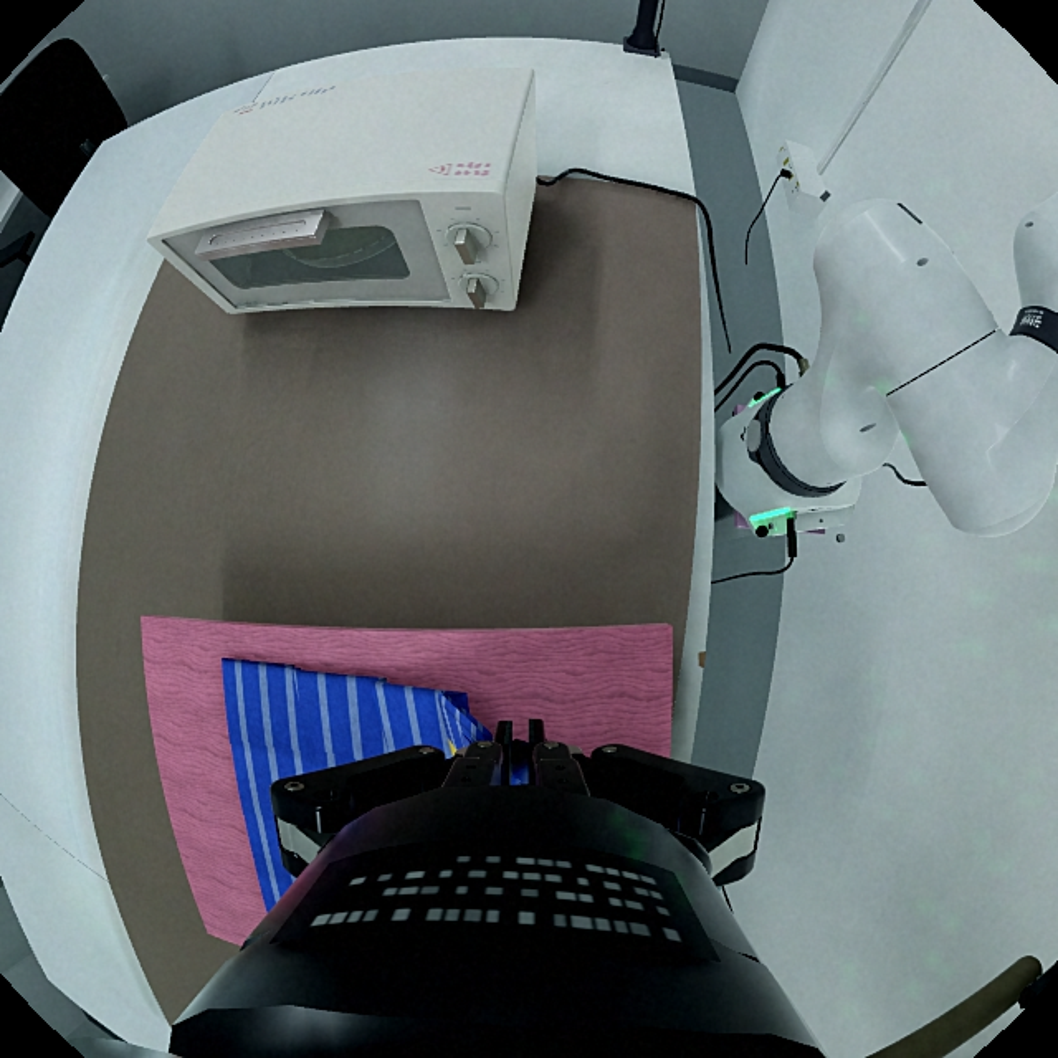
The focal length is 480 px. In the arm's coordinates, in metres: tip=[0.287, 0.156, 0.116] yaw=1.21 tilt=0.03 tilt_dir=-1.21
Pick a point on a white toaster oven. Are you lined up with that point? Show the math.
White toaster oven: at (430, 157)
Where the gripper would land: (529, 670)
Error right in the picture ~ -0.075 m
Error up in the picture ~ 0.386 m
Picture right, in the arm's axes = (cos(yaw), sin(yaw)) = (cos(1.21), sin(1.21)) = (0.353, 0.936)
Picture up, in the arm's axes = (-sin(yaw), cos(yaw)) = (-0.936, 0.353)
Move = error right * picture right + error up * picture up = -0.075 * (0.353, 0.936) + 0.386 * (-0.936, 0.353) = (-0.388, 0.066) m
New position = tip + move = (0.287, 0.156) + (-0.388, 0.066) = (-0.101, 0.222) m
Length of the move = sqrt((-0.388)**2 + 0.066**2) = 0.394 m
Lined up (within 0.02 m)? 0.394 >= 0.02, so no
